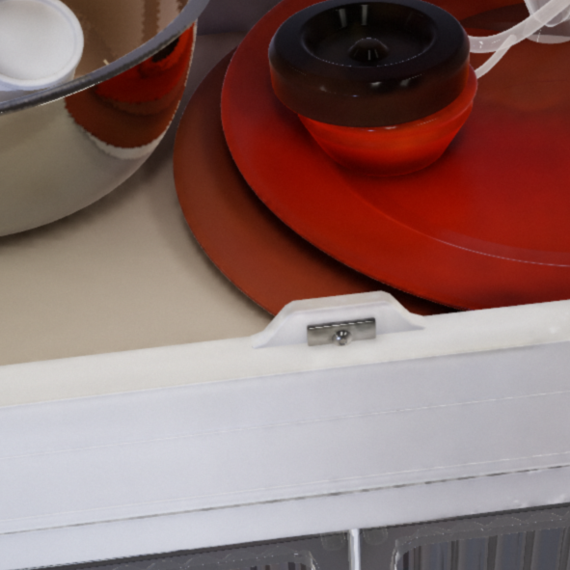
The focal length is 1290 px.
The small red pot located at column 415, row 142 is how far from the camera in mm?

I'd say 449 mm.

Roughly how far is the spot at pixel column 444, row 53 from the small red pot located at column 415, row 142 in the actual scene in mm?

Just about 32 mm.

How much distance separates the camera from the spot at pixel column 444, row 53 in mm?

Somewhere near 444 mm.

How far away from the viewer does the black disc located at column 416, row 74 sit in mm?

Close to 434 mm.

What distance separates the spot at pixel column 62, row 304 from the camera in mm?

Somewhere near 426 mm.

distance from camera to the spot at pixel column 510, row 253 in mm?

Looks like 425 mm.

If I'm looking through this camera, how far away is the spot at pixel column 71, row 119 in mm?

Around 406 mm.

